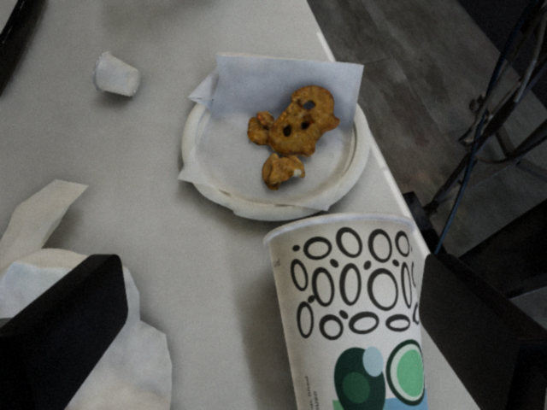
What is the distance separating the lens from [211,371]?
0.682ft

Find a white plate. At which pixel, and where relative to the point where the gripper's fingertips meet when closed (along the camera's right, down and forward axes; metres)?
(259, 207), offset (-0.009, -0.017, 0.132)

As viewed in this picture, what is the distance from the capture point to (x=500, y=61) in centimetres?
53.0

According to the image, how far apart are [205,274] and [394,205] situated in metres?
0.149

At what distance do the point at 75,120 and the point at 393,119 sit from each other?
4.245 ft

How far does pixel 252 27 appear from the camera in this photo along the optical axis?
350mm

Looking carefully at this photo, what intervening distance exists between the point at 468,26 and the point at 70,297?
201.3 cm

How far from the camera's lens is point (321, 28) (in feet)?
5.364

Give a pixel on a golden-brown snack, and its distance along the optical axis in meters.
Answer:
(323,119), 0.261 meters

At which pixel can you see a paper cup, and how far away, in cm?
[367,269], 15.5 cm

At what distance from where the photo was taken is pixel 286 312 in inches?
6.76

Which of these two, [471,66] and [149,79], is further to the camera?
[471,66]

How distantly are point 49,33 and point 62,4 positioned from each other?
1.94 inches

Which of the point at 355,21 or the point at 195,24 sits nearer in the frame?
the point at 195,24

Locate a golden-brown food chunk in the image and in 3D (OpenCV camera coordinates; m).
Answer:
[267, 169], at (-0.004, -0.028, 0.260)

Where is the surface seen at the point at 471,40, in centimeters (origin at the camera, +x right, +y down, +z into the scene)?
(92.3, -76.8, 155.6)

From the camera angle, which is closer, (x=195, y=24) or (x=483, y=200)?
(x=195, y=24)

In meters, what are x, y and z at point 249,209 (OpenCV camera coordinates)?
(-0.018, 0.003, 0.240)

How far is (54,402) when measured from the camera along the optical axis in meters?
0.066

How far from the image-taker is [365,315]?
15.0 cm

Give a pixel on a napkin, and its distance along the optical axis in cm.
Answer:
(228,139), 27.8 cm

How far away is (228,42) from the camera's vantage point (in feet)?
1.119
